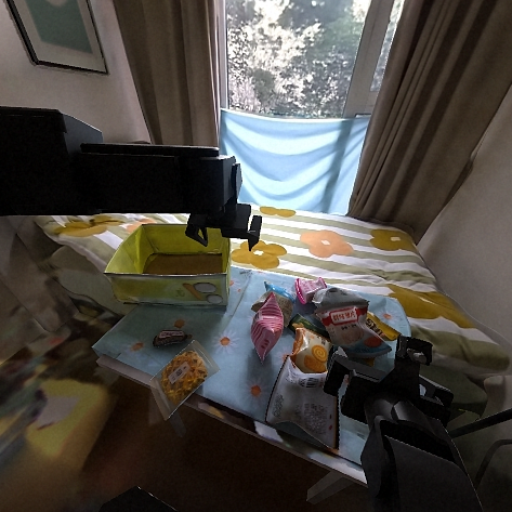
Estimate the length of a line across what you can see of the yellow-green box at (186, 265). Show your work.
Actual size: about 32.9 cm
Edge pixels: (109, 260), (230, 268)
Size in pixels = sqrt((230 - 109)^2 + (268 - 260)^2) = 121 px
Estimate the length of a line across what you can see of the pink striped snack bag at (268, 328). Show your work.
Actual size: about 6.6 cm
Edge pixels: (253, 319), (280, 336)
Size in pixels = sqrt((280 - 253)^2 + (336 - 319)^2) = 32 px
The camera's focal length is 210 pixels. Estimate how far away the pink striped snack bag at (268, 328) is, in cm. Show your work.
Depth = focal length * actual size / size in pixels = 210 * 6.6 / 32 = 43.3 cm
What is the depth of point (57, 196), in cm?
22.2
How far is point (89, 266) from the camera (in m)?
0.994
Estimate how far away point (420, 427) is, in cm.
20.7
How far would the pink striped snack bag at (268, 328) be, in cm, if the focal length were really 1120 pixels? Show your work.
Depth = focal length * actual size / size in pixels = 1120 * 6.6 / 32 = 231.0 cm
